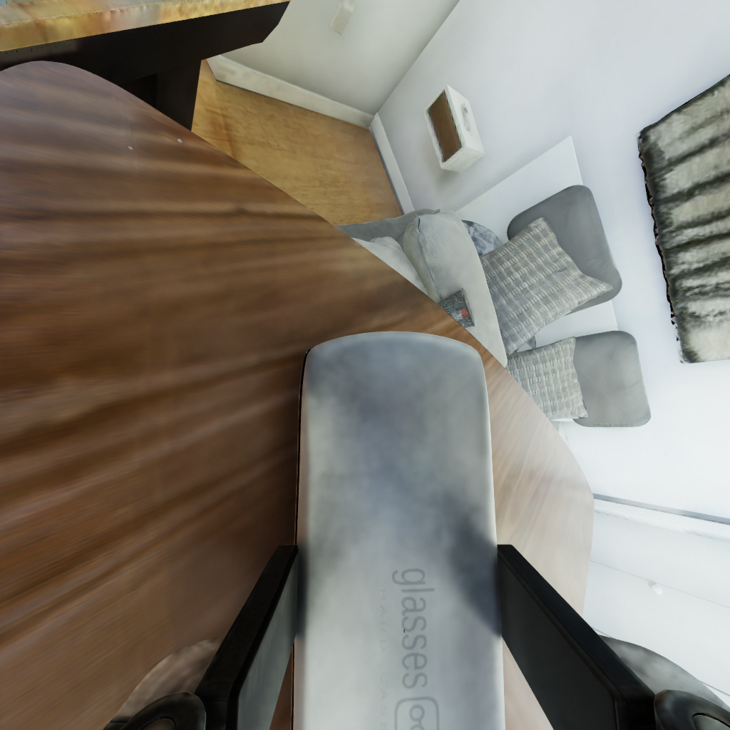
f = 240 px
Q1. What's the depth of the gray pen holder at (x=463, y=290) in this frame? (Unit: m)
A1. around 0.675 metres

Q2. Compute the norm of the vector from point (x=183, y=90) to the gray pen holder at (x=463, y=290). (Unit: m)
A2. around 0.711 metres

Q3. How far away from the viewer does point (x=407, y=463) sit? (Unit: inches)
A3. around 2.6 inches

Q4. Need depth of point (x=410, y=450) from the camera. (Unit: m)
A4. around 0.067 metres

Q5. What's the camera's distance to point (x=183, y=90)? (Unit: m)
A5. around 0.436 metres

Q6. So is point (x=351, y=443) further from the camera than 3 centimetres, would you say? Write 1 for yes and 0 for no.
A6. 1

